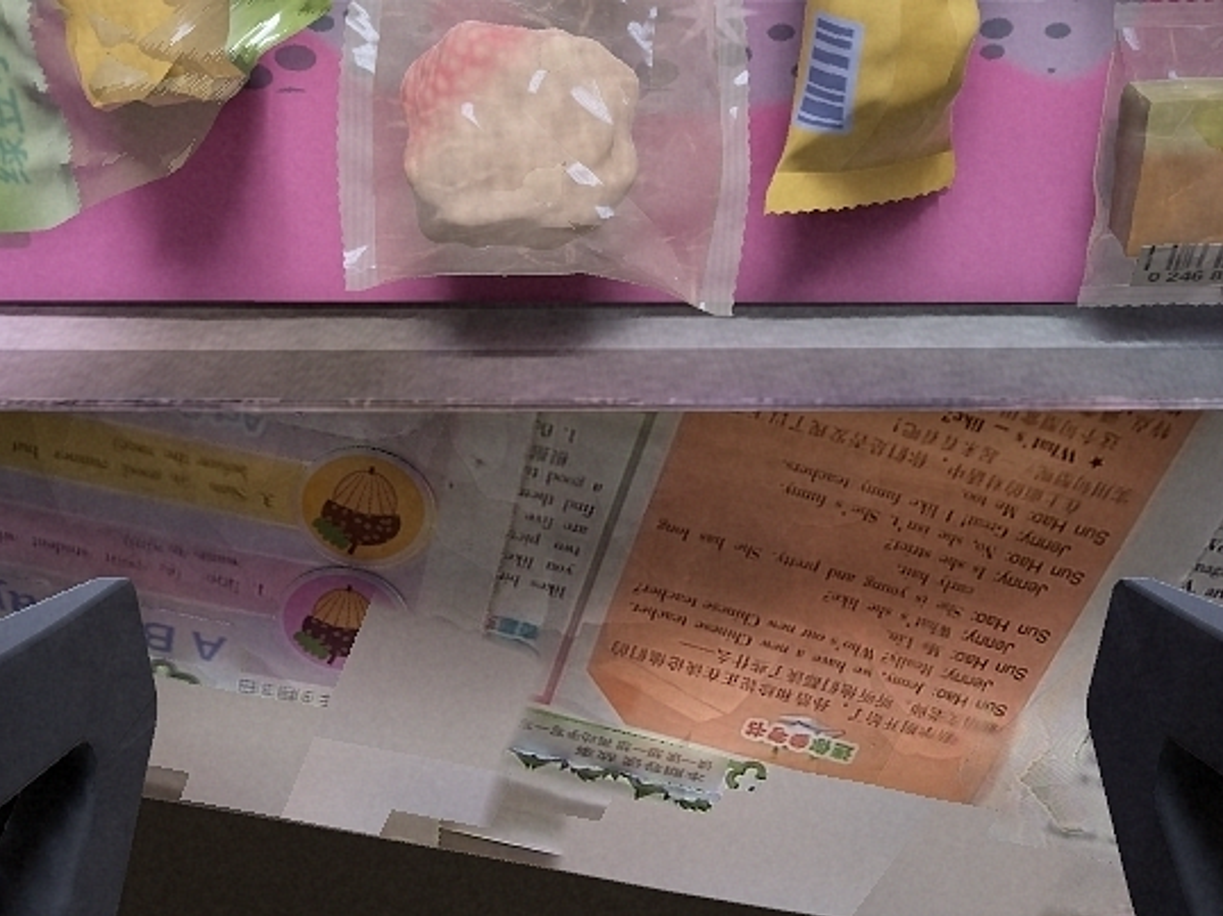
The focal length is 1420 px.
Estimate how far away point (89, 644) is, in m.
0.11
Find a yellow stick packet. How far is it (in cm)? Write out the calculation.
Position in the image: (887, 119)
Endpoints: (794, 95), (952, 121)
Apparent span = sqrt((952 - 794)^2 + (121 - 95)^2) = 160 px
Physical span ≈ 2.7 cm
Depth = focal length * physical span / apparent span = 1420 * 2.7 / 160 = 24.0 cm
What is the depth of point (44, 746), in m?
0.10
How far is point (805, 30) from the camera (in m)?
0.23
